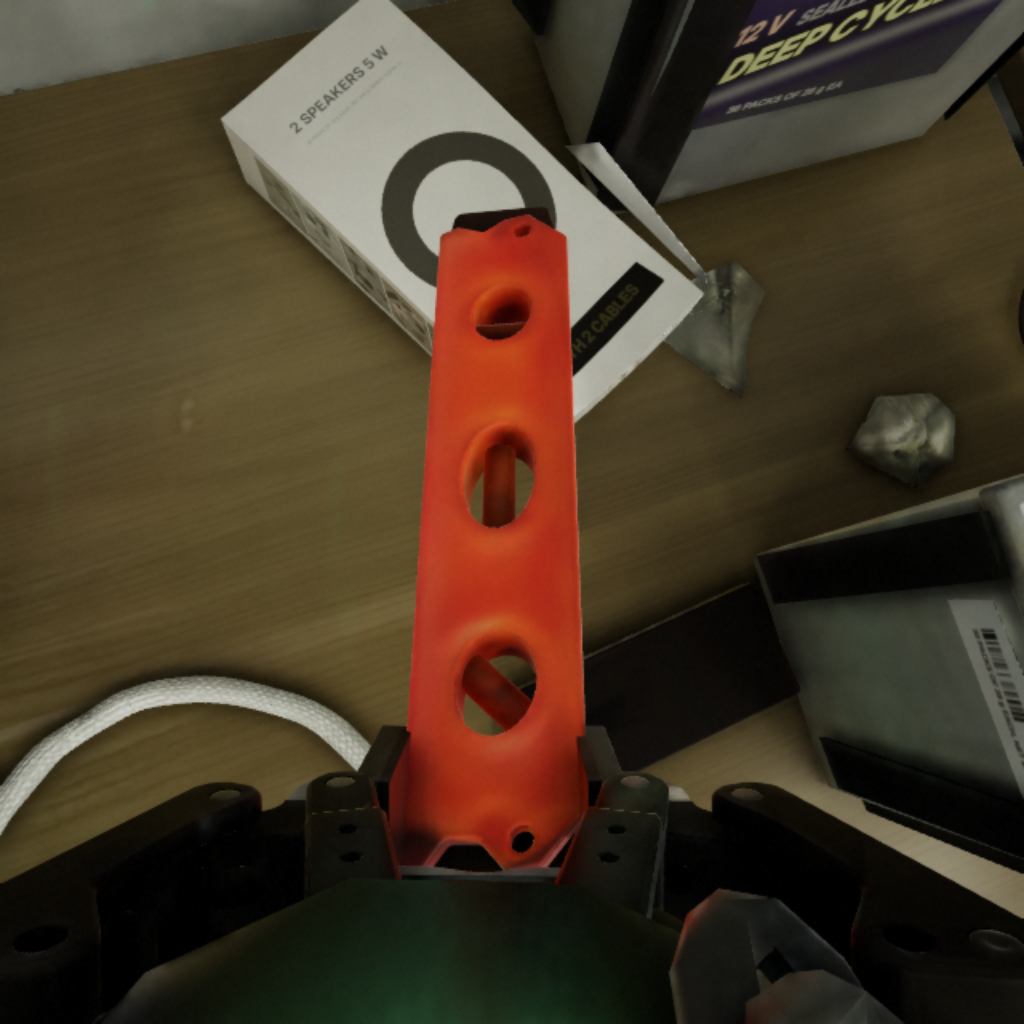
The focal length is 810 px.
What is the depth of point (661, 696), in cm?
42.9
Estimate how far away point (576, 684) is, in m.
0.18
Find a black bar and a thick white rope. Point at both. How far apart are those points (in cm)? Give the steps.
Black bar: pixel (671, 698), depth ~ 42.9 cm
Thick white rope: pixel (32, 768), depth ~ 39.4 cm
Offset in the image plane ~ 31.9 cm
Depth offset = 42.9 - 39.4 = 3.5 cm
Distance = sqrt(offset in the image plane**2 + depth offset**2) = sqrt(31.9**2 + 3.5**2) = 32.1 cm
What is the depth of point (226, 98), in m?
0.47
